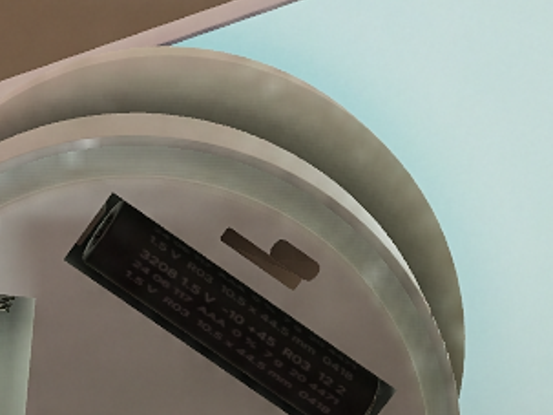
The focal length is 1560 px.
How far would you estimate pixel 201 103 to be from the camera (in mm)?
229

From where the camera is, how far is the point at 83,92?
0.227 m

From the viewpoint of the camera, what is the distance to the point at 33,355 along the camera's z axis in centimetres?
21.0

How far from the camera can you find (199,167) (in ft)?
0.690

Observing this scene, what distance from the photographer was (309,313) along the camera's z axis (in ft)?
0.695

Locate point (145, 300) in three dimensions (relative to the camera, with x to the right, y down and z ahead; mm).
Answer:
(-18, 13, 210)

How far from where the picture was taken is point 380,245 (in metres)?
0.214

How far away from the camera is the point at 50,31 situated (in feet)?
3.240

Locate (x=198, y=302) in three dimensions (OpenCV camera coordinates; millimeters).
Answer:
(-10, 13, 209)

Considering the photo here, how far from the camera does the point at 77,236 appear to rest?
20.6 cm

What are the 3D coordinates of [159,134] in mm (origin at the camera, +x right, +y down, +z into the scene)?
(-16, -10, 209)

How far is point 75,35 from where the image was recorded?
99.0 cm
